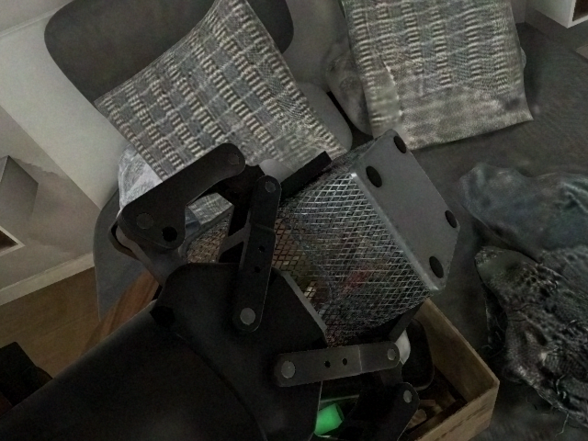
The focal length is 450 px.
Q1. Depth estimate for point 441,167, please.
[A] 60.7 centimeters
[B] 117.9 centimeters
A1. B

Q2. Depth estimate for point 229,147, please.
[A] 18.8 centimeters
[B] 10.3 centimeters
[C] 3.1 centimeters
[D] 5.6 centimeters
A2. A

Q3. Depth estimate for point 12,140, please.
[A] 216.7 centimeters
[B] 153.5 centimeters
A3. B

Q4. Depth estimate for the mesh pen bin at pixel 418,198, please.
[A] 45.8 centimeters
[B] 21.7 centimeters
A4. B

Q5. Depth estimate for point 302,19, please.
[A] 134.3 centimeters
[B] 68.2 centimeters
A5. A

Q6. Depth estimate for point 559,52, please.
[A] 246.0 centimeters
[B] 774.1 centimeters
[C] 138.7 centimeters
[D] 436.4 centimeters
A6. C

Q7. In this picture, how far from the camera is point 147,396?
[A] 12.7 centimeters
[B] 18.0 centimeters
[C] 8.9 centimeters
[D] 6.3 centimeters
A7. A

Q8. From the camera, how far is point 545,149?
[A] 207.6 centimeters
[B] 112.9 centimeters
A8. B

